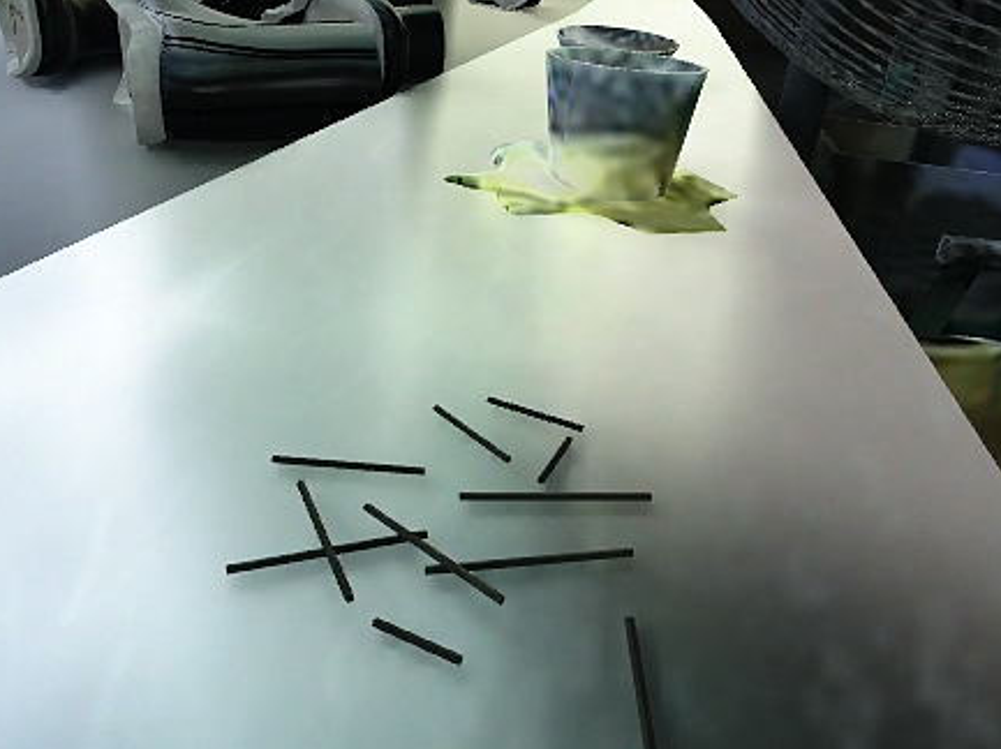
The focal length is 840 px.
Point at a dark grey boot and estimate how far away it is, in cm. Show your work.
Pixel: (188, 56)
Edge pixels: (122, 56), (376, 46)
Span in pixels = √((376 - 122)² + (56 - 46)²) = 254 px
True span ≈ 14.1 cm
Distance = focal length · true span / span in pixels = 840 · 14.1 / 254 = 46.6 cm
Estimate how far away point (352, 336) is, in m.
0.191
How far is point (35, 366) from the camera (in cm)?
16.8
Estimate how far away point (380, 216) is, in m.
0.274
